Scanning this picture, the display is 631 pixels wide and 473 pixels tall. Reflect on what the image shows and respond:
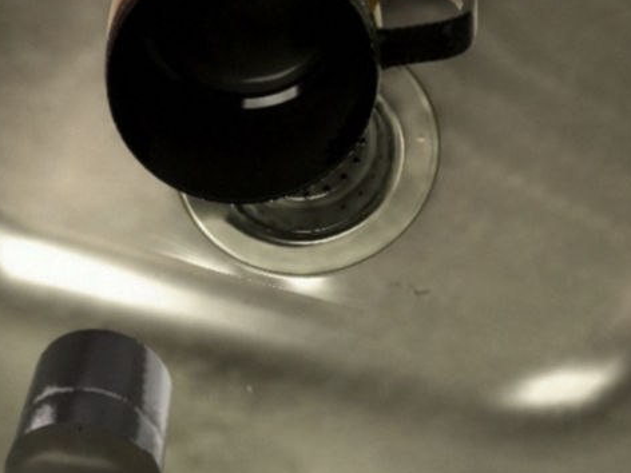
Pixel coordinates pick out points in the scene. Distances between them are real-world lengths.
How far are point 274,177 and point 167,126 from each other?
2.06 inches

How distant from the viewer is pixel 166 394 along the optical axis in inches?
6.03

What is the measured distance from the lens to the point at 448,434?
1.537 feet

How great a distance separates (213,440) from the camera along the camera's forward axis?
408mm

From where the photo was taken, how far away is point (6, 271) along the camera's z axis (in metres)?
0.431

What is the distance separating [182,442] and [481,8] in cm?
22.0

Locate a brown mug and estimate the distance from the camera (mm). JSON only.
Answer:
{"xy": [194, 84], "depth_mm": 395}

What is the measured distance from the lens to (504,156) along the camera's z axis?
433mm

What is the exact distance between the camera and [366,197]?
448 millimetres

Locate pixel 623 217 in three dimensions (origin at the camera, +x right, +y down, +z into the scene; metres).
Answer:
(0.136, -0.008, 0.448)

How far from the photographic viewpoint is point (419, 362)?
47.5 centimetres

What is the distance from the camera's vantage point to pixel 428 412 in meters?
0.471

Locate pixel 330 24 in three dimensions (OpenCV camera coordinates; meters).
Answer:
(0.005, -0.086, 0.393)
